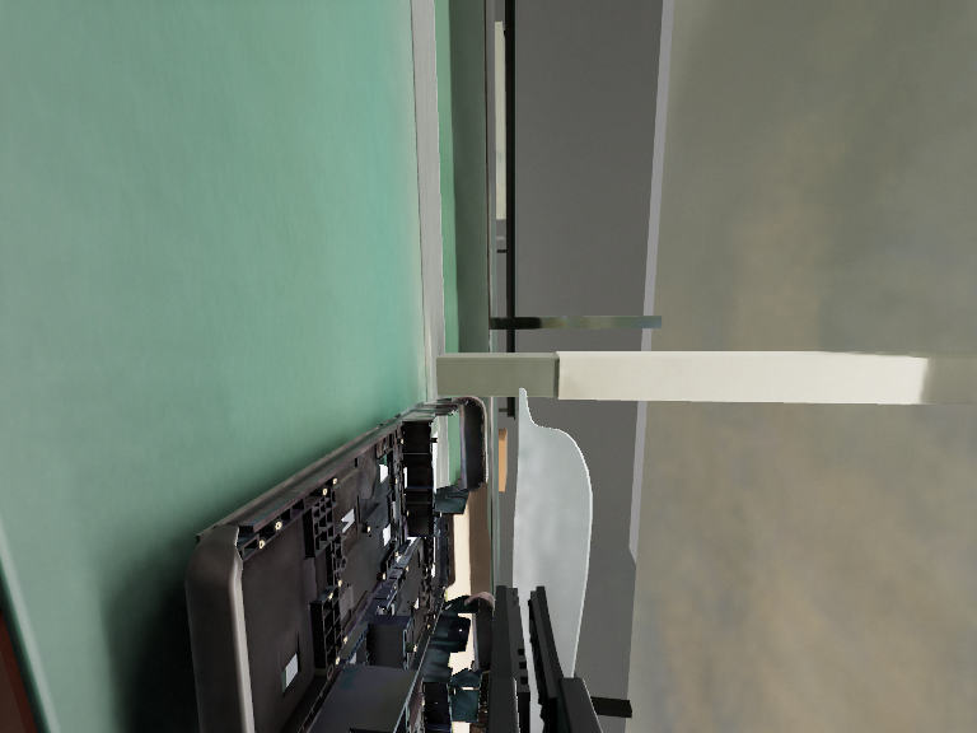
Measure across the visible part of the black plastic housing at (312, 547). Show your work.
Physical span: about 16.6 cm
Opposite edges: (198, 709), (416, 403)
Span in the image = sqrt((416 - 198)^2 + (709 - 403)^2) = 376 px
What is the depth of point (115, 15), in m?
0.078
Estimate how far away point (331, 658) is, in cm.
12.9
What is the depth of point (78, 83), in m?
0.072
